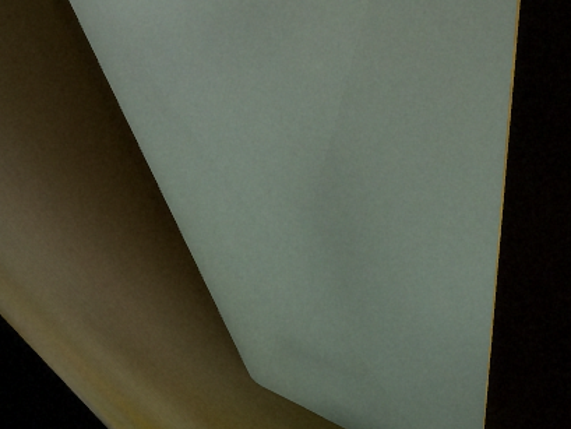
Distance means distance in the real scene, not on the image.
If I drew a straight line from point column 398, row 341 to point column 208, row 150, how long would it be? 5.1 centimetres.
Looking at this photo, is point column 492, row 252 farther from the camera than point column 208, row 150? No.
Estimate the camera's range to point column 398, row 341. 6.7 centimetres.
